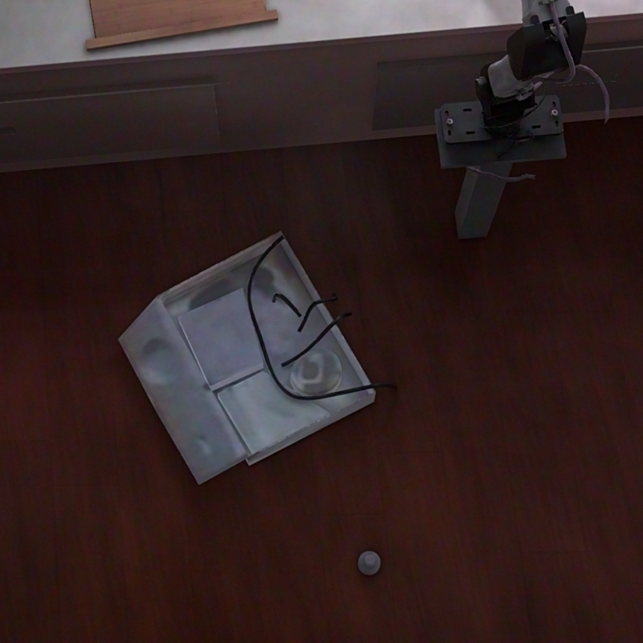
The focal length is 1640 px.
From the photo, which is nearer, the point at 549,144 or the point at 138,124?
the point at 549,144

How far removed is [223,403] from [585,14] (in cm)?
96.2

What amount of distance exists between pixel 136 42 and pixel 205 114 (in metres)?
0.27

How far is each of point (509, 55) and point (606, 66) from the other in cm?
67.6

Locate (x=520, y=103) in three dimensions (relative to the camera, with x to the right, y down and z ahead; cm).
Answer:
(32.3, -35.3, 264.9)

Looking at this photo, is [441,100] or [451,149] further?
[441,100]

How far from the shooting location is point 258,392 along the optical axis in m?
3.06

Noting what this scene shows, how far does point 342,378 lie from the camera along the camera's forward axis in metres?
3.10

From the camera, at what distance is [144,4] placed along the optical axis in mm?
2809

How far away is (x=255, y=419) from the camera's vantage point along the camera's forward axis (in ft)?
9.98

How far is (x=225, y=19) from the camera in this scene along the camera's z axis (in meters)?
2.80

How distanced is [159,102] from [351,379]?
63.2 cm

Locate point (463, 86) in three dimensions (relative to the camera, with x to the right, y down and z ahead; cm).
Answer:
(26.1, -43.3, 301.8)

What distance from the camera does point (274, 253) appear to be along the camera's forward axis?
3178 mm

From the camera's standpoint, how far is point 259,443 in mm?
3029

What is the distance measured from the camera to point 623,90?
3.11m
